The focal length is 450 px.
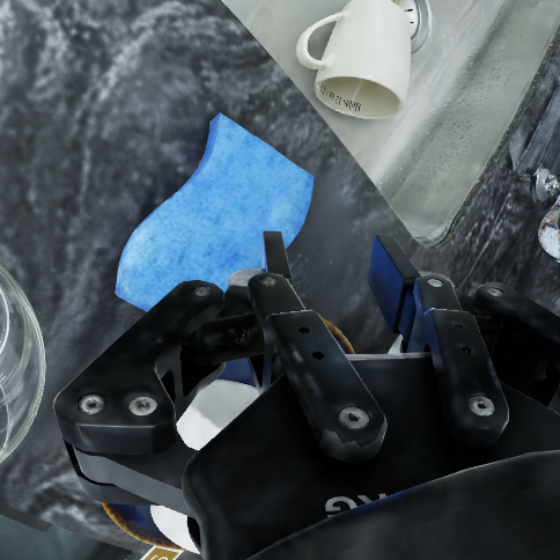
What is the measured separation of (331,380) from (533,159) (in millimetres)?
451

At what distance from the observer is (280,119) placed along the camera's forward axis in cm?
27.8

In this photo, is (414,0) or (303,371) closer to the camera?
(303,371)

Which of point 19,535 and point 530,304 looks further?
point 19,535

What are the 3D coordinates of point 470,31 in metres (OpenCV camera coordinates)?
(0.276, -0.341, 0.527)

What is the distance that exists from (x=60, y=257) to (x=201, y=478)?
0.205 m

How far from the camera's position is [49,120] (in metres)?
0.209

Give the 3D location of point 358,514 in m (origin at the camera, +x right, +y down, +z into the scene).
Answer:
(0.009, 0.026, 0.044)

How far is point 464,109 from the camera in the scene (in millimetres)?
484

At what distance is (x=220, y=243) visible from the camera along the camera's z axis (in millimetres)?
241

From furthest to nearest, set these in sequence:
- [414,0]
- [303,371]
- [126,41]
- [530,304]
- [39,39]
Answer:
1. [414,0]
2. [126,41]
3. [39,39]
4. [530,304]
5. [303,371]

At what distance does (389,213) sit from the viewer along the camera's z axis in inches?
13.73

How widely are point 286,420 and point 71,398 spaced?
4.1cm

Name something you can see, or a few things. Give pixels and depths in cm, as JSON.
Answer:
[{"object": "cream mug", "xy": [356, 70], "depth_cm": 37.1}, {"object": "faucet handle", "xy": [553, 247], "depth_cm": 35.6}]

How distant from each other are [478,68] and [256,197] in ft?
1.452

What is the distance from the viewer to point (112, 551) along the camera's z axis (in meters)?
0.356

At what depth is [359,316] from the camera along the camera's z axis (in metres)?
0.364

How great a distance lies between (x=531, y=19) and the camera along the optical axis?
0.486 m
